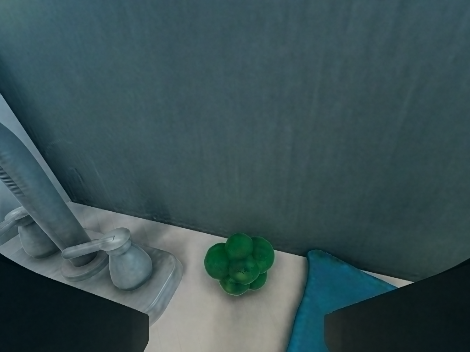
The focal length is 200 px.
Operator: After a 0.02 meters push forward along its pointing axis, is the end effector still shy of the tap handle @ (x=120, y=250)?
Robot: yes
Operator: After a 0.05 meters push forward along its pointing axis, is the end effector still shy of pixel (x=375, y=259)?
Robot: yes
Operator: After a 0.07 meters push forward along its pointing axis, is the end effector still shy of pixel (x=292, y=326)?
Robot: no
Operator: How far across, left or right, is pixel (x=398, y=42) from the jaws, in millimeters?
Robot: Maybe 73 millimeters to the right.
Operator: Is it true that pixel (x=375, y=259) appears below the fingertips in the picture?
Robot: No.
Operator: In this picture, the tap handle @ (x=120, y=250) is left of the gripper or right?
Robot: The tap handle @ (x=120, y=250)? left.
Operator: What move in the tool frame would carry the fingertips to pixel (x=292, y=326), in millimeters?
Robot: The gripper should go 39 millimeters to the right, 39 millimeters down and 50 millimeters forward.
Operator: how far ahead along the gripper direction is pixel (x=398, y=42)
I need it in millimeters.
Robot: Around 5 millimeters forward.
